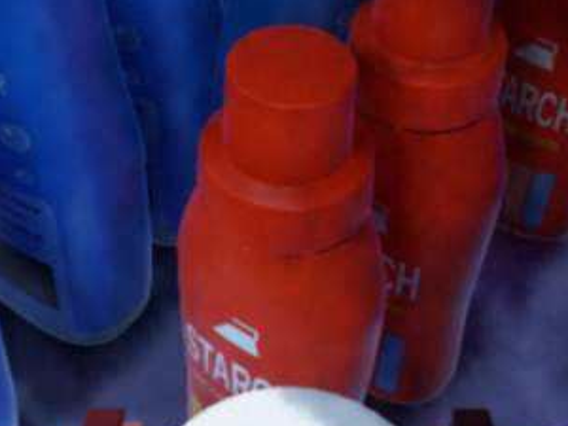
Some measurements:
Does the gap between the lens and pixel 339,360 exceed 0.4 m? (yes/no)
no

